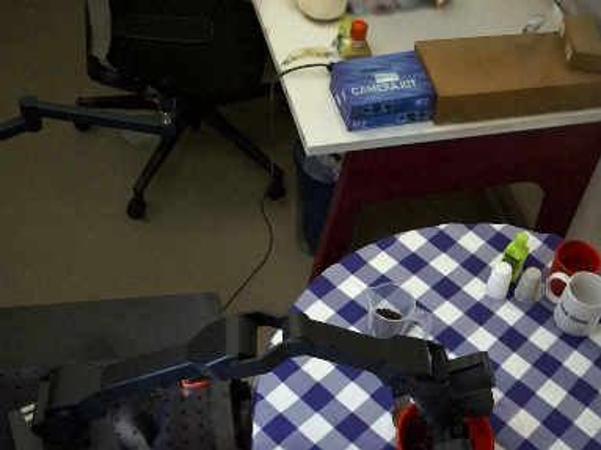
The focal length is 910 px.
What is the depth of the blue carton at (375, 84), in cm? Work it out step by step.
Physical size ≈ 20.4 cm
Endpoints: (337, 91), (426, 77)
Size in the image = √((426 − 337)² + (91 − 77)²) = 90 px
Depth = focal length × physical size / size in the image = 910 × 20.4 / 90 = 206.3 cm
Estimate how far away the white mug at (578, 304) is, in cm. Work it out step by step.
Physical size ≈ 11.7 cm
Endpoints: (577, 273), (580, 335)
Size in the image = √((580 − 577)² + (335 − 273)²) = 62 px
Depth = focal length × physical size / size in the image = 910 × 11.7 / 62 = 171.7 cm
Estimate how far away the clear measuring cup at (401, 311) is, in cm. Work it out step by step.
Physical size ≈ 10.1 cm
Endpoints: (369, 311), (426, 311)
Size in the image = 426 − 369 = 57 px
Depth = focal length × physical size / size in the image = 910 × 10.1 / 57 = 161.2 cm
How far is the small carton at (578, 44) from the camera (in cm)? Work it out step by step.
Physical size ≈ 8.8 cm
Endpoints: (563, 49), (600, 38)
Size in the image = √((600 − 563)² + (49 − 38)²) = 39 px
Depth = focal length × physical size / size in the image = 910 × 8.8 / 39 = 205.3 cm
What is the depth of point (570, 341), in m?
1.717
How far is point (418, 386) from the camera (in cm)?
129.3
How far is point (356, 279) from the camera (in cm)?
173.6
